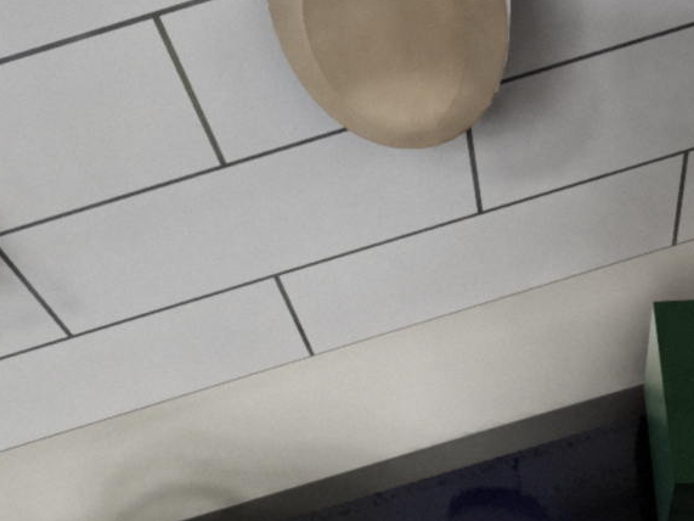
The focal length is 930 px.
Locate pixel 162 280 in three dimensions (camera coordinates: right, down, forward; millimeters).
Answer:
(-41, 4, 207)

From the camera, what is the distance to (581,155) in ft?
0.671

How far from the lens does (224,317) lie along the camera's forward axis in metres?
0.222

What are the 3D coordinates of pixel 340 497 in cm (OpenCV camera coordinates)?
(-0.1, 5.5, 21.4)

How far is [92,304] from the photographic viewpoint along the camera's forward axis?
0.209 metres

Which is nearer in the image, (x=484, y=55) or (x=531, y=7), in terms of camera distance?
(x=484, y=55)

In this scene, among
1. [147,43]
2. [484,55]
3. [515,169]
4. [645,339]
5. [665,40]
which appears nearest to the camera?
[484,55]

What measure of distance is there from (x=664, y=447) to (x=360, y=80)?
0.091m

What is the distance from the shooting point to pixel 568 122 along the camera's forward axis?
0.196 meters

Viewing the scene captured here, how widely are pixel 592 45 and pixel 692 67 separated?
26 millimetres

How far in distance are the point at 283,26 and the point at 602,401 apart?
0.398 feet

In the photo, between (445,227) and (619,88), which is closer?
(619,88)

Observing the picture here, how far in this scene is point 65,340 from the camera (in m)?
0.216

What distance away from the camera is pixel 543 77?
0.185 meters

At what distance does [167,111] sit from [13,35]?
0.029m

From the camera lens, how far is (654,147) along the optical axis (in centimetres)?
20.8

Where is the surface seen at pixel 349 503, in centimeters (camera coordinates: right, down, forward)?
(0.1, 5.6, 21.2)

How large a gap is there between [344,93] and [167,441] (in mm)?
122

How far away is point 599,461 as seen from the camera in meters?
0.205

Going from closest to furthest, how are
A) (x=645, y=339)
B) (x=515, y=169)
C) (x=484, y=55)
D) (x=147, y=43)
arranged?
(x=484, y=55)
(x=147, y=43)
(x=515, y=169)
(x=645, y=339)

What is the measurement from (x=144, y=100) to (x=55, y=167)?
2.3cm

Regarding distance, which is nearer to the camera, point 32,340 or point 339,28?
point 339,28

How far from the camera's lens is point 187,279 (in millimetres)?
209
